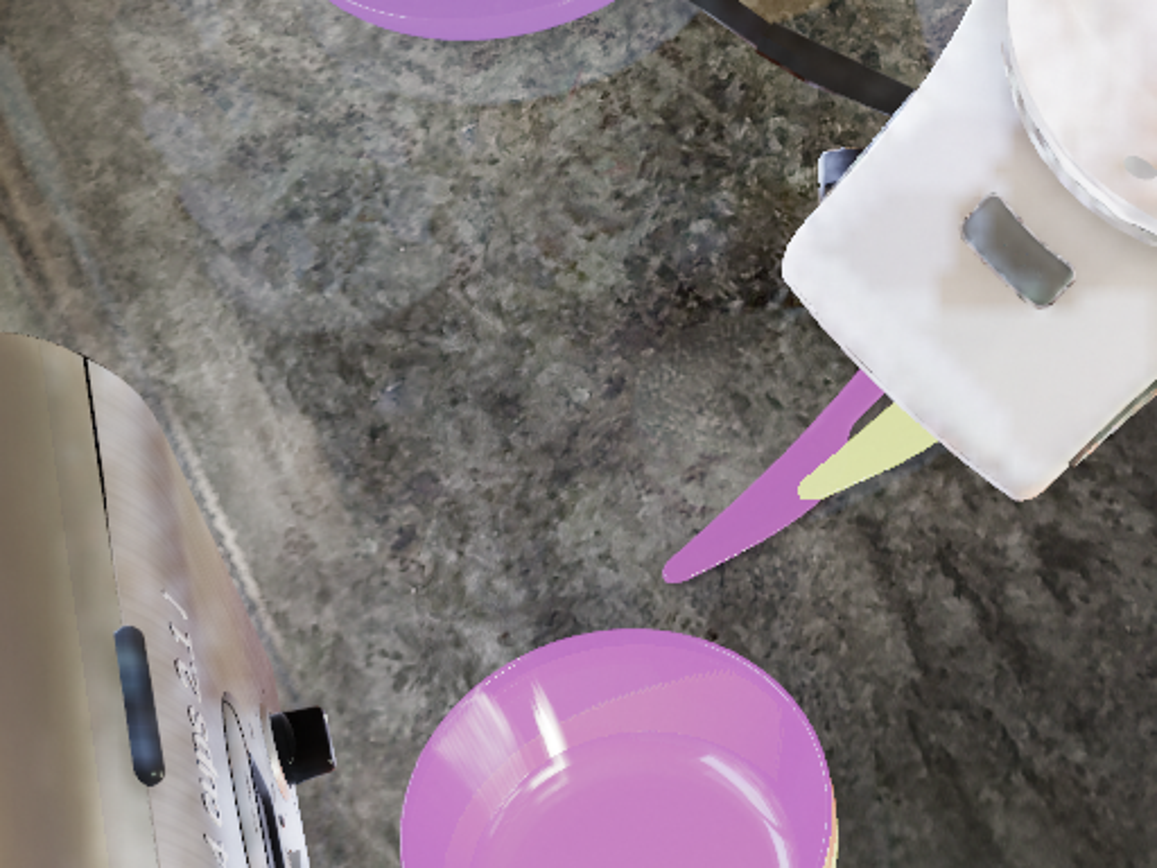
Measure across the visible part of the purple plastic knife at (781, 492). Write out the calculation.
Real span ≈ 1.9 cm
Opposite edges: (763, 474), (802, 513)
Span in pixels = √((802 - 763)² + (513 - 474)²) = 55 px
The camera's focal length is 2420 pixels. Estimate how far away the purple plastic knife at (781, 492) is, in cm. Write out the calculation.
Depth = focal length · real span / span in pixels = 2420 · 1.9 / 55 = 83.6 cm
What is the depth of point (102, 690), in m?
0.38
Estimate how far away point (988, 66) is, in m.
0.42
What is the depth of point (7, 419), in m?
0.41
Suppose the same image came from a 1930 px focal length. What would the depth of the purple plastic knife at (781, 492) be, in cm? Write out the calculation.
Depth = focal length · real span / span in pixels = 1930 · 1.9 / 55 = 66.7 cm
